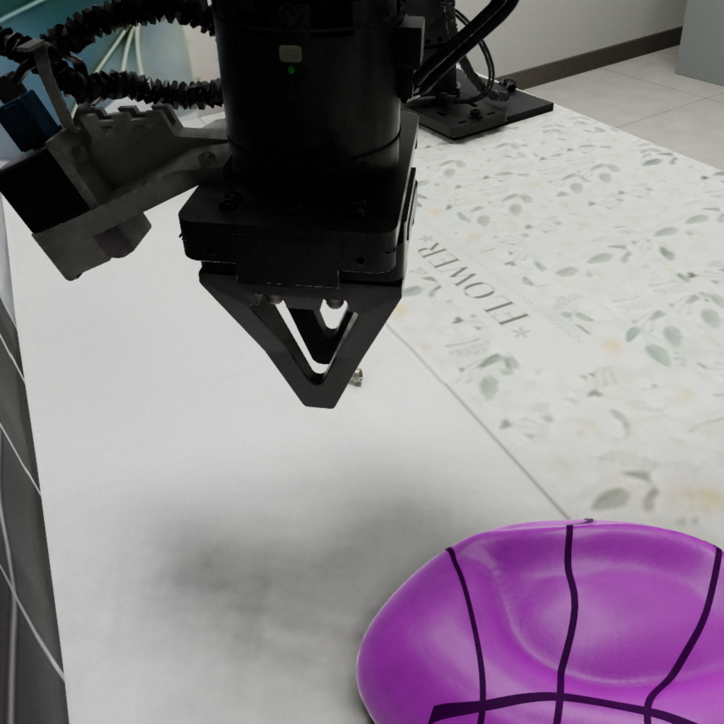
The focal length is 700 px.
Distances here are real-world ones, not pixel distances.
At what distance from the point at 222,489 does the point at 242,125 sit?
0.209m

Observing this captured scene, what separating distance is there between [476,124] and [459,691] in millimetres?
587

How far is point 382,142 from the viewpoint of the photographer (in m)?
0.218

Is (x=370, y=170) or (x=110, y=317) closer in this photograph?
(x=370, y=170)

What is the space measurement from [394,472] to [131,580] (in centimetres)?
13.7

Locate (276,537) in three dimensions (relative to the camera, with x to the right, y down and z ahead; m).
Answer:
(-0.041, 0.085, 0.337)

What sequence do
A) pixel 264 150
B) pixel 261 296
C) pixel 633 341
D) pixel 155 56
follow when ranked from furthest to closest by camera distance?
pixel 155 56 > pixel 633 341 > pixel 261 296 > pixel 264 150

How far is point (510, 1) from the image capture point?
0.196 meters

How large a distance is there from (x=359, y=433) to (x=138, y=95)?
0.679 feet

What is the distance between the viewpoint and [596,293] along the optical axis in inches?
18.68

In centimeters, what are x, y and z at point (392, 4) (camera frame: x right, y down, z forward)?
(0.9, -10.0, 19.7)

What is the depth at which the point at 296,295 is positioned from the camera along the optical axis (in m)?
0.233

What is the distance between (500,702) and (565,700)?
0.070 ft

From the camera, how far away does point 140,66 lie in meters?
0.816

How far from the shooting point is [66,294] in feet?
1.774

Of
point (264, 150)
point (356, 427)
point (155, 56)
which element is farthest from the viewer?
point (155, 56)

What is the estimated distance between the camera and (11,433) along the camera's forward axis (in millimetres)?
387

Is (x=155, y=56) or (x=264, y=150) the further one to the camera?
(x=155, y=56)

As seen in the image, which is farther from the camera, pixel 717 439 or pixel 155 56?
pixel 155 56

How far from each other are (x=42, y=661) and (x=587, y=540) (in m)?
0.221

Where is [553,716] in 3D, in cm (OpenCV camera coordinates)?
(6.3, 11.6, 22.9)

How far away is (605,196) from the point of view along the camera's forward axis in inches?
23.07

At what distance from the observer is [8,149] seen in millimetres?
793
